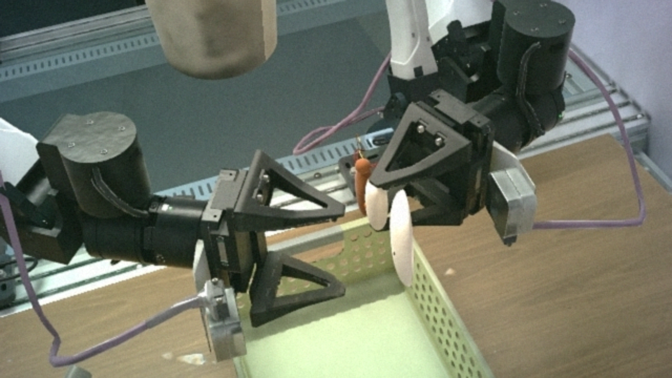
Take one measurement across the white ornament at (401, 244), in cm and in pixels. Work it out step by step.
True size ≈ 7.0 cm
Edges: (398, 192), (404, 284)
Apparent size = √((404 − 398)² + (284 − 192)²) = 92 px
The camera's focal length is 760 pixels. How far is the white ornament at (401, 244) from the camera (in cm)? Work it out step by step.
Distance from the camera = focal length × true size / apparent size = 760 × 7.0 / 92 = 57.8 cm
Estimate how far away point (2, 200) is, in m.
0.587
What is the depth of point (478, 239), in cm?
88.4
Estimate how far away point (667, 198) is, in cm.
91.1
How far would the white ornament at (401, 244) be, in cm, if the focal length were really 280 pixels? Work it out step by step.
Distance from the camera = focal length × true size / apparent size = 280 × 7.0 / 92 = 21.3 cm
